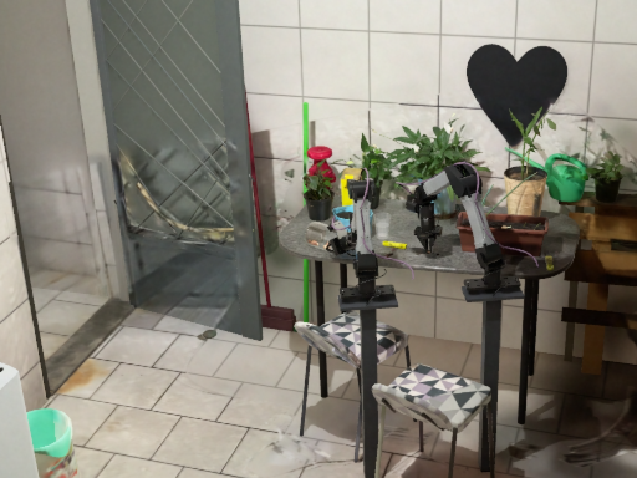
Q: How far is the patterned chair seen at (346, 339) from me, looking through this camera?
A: 4.07 m
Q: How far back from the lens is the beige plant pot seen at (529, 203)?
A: 4.18 m
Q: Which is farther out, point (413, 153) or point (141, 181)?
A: Point (141, 181)
